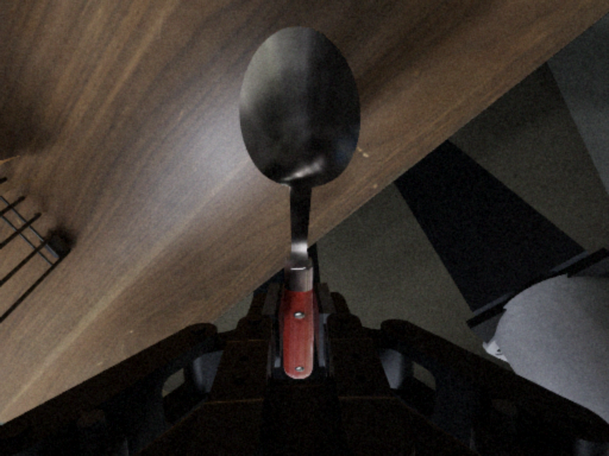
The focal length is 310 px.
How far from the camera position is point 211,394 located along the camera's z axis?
0.068m

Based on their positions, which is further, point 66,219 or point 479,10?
point 66,219

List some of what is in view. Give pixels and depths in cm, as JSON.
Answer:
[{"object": "dark wire rack", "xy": [58, 244], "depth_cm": 30.4}, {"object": "red handled utensil", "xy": [284, 114], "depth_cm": 10.4}]

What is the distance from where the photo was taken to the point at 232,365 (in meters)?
0.078

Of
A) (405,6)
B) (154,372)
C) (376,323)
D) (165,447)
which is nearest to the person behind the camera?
(165,447)

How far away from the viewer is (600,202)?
53.16 inches

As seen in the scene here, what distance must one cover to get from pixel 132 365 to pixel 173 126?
0.218m

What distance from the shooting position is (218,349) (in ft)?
0.336

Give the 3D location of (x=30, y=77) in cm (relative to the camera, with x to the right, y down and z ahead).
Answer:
(-20.4, -11.2, 23.4)

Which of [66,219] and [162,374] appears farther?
[66,219]

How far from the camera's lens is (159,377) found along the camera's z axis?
8.6 cm

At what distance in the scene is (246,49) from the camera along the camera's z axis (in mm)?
228

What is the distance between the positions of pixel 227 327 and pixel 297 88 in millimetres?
1793

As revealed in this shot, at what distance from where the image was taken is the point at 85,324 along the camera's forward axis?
1.280ft

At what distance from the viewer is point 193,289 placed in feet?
1.186

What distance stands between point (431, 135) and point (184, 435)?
27.2cm

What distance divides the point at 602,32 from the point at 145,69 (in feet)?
3.402

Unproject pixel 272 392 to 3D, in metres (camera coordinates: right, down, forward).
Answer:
(-0.008, 0.040, 0.077)
